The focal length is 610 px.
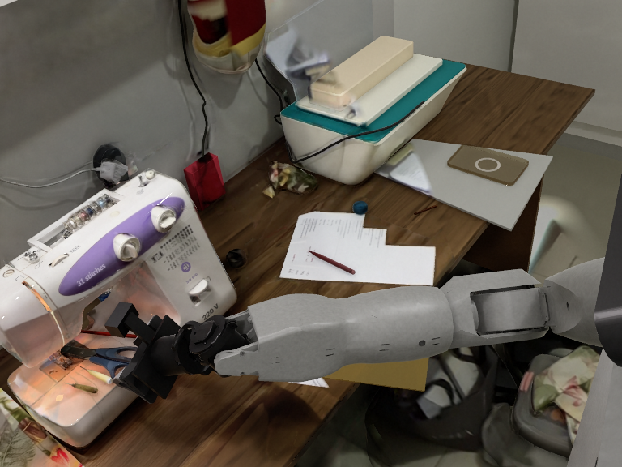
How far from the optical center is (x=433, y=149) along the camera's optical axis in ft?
4.857

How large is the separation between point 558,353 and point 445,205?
0.748 meters

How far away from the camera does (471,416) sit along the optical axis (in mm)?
1557

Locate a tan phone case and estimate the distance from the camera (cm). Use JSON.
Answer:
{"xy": [507, 174], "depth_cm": 136.9}

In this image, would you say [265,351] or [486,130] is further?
[486,130]

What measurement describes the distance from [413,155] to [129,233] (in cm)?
77.1

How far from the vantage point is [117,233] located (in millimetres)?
924

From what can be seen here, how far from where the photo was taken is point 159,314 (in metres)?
1.031

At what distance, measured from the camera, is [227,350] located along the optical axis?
2.591 ft

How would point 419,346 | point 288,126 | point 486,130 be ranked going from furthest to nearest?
point 486,130 > point 288,126 > point 419,346

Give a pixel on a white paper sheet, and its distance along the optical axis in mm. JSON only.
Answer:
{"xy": [415, 261], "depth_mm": 1199}

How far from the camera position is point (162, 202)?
0.979 m

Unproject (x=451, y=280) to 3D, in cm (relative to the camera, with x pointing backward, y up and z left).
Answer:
(-91.2, -6.9, -20.9)

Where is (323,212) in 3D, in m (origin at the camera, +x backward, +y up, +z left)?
(-1.350, 0.047, -0.028)

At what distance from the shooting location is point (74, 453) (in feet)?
3.132

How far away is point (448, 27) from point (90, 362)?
1766mm

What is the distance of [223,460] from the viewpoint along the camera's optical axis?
919 mm

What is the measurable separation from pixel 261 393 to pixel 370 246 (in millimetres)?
393

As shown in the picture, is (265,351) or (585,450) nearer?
(585,450)
